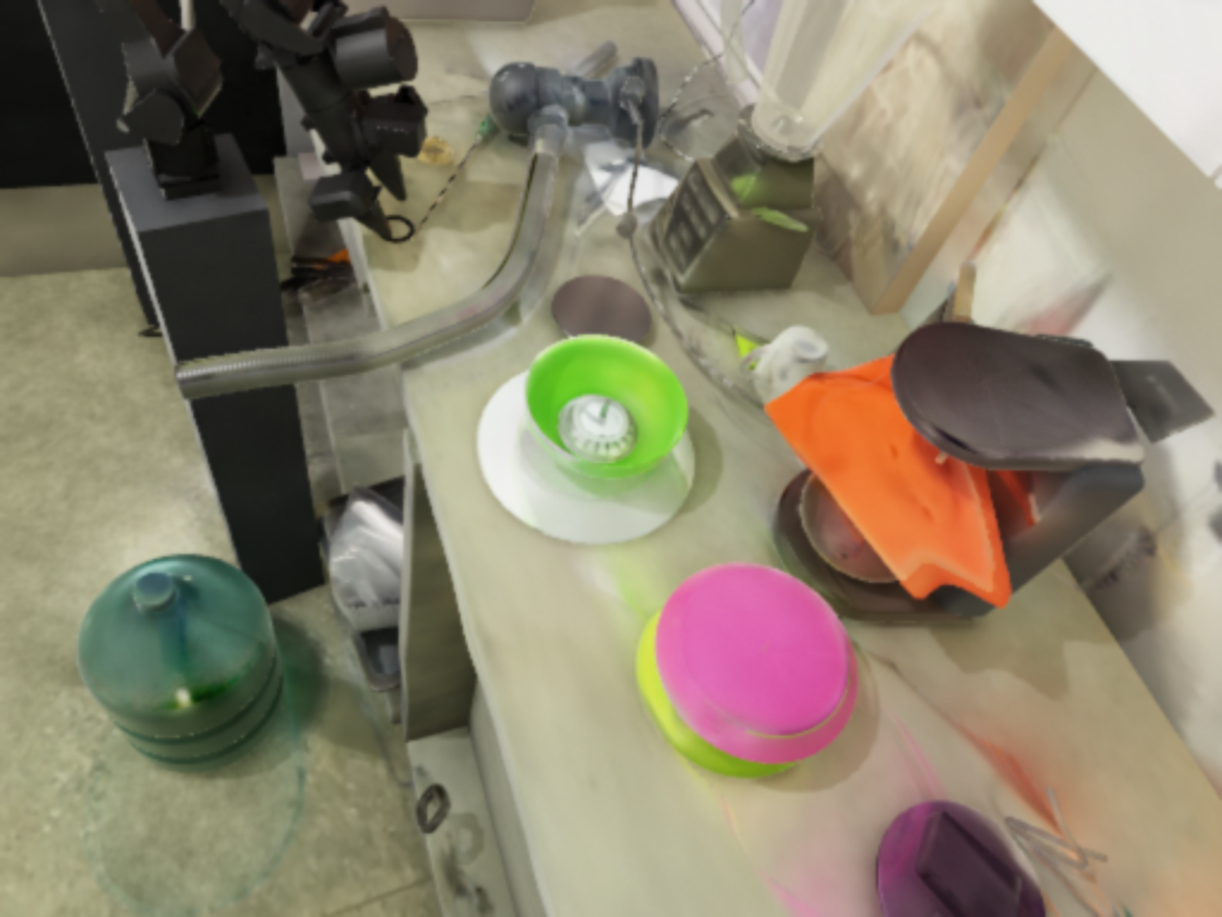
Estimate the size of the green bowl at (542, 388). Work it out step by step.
True size: about 15.7 cm
Edge pixels: (525, 407), (686, 407)
Size in pixels = 686 - 525 = 161 px
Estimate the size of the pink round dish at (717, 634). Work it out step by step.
True size: about 17.6 cm
Edge pixels: (678, 585), (832, 739)
Size in pixels = sqrt((832 - 678)^2 + (739 - 585)^2) = 218 px
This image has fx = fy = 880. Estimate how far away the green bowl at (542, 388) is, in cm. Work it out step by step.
Depth = focal length * true size / size in pixels = 880 * 15.7 / 161 = 85.8 cm
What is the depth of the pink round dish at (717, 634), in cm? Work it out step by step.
Depth = focal length * true size / size in pixels = 880 * 17.6 / 218 = 71.0 cm
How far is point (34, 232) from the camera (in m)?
2.15
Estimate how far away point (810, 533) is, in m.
0.82
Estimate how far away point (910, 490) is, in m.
0.74
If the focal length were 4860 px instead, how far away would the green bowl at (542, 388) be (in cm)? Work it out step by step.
Depth = focal length * true size / size in pixels = 4860 * 15.7 / 161 = 473.9 cm
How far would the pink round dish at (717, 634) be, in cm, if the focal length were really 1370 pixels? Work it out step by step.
Depth = focal length * true size / size in pixels = 1370 * 17.6 / 218 = 110.6 cm
